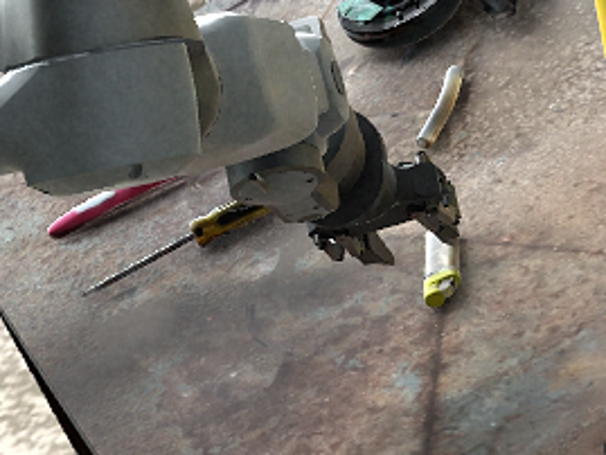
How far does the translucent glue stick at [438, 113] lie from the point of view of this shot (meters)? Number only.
2.43
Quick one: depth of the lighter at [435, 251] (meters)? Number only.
2.28
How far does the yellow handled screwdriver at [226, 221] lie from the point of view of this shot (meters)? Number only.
2.43
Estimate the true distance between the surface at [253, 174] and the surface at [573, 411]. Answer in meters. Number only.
0.34
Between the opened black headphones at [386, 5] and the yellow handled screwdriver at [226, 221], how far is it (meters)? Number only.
0.23
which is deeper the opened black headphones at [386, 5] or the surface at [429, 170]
opened black headphones at [386, 5]
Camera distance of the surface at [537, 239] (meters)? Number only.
2.26
